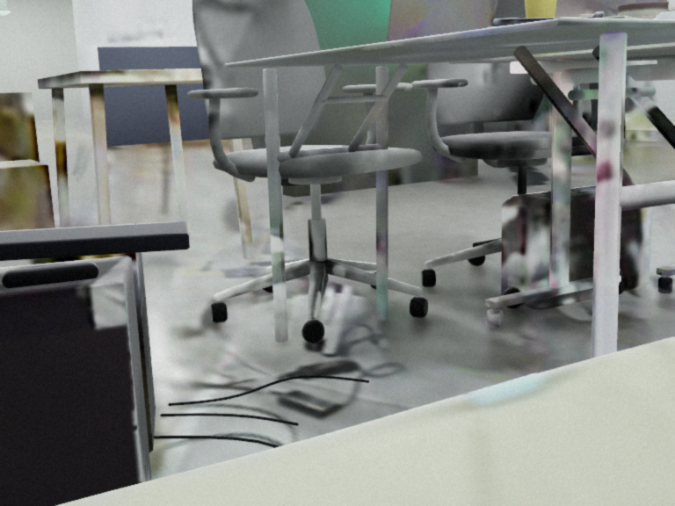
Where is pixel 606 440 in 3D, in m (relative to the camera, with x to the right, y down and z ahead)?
(0.135, 0.094, 0.397)

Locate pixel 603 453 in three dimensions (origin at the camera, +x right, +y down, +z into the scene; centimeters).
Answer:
(12.9, 9.7, 38.3)

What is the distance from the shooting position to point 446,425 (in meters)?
0.424

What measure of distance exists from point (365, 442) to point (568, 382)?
143 mm

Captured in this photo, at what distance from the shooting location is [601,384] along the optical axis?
0.470 meters

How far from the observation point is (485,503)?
1.123 ft

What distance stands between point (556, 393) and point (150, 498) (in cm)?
23.8

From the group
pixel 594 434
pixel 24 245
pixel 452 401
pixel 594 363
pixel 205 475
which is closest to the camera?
pixel 205 475

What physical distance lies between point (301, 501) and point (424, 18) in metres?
1.614

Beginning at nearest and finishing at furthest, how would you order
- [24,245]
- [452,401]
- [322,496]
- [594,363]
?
[322,496] < [452,401] < [594,363] < [24,245]

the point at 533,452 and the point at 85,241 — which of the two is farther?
the point at 85,241

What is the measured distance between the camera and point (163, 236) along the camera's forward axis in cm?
134.2

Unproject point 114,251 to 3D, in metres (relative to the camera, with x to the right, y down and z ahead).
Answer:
(-0.376, -0.002, 1.336)

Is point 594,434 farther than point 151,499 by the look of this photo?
Yes

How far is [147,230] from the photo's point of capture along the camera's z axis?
54.78 inches

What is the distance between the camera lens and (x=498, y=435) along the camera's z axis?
409mm

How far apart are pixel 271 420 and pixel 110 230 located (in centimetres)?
52.8

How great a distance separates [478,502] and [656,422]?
0.421ft

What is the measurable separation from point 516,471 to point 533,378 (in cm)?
12.5

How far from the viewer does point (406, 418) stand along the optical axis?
0.435 m

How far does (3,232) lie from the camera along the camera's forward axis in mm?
1432

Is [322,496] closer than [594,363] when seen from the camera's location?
Yes

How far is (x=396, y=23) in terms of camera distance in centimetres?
176.5
